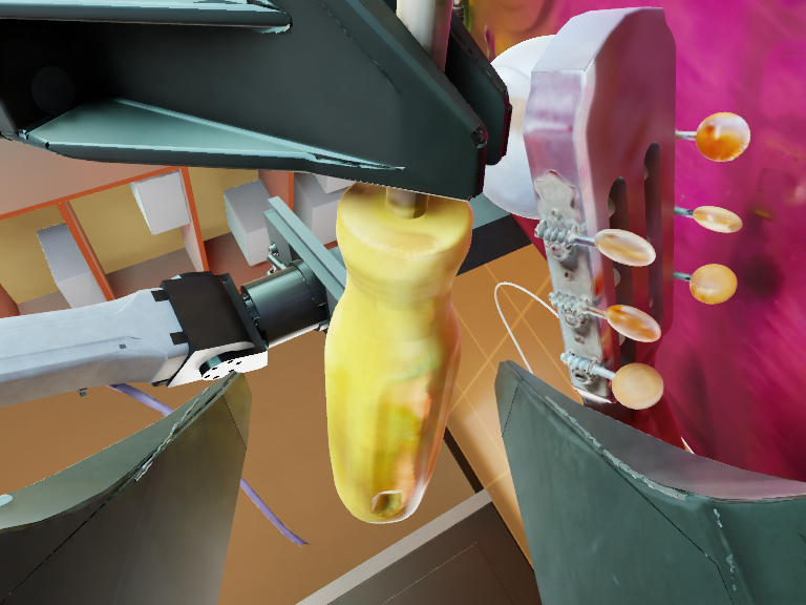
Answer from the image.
Question: Robot, how far are your fingertips from the guitar headstock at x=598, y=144, in cm? Digits only.
Answer: 11.6

Question: From this vantage point, how far off is the point at x=663, y=220, in cm? Digits only.
Answer: 25.7

Question: Looking at the gripper, is the point at x=663, y=220 off to its left or its right?
Answer: right

